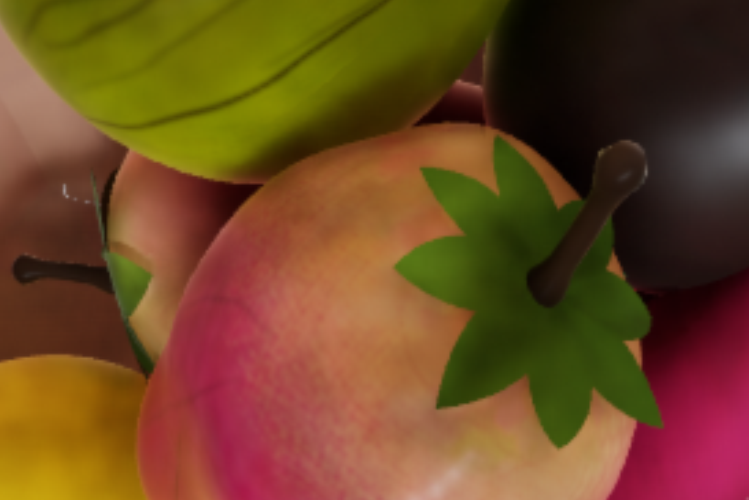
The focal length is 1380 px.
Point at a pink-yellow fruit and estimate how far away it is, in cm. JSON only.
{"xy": [470, 413], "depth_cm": 13.3}
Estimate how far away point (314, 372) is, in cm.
13.4
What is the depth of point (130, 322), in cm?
20.0
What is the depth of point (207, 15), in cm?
14.0
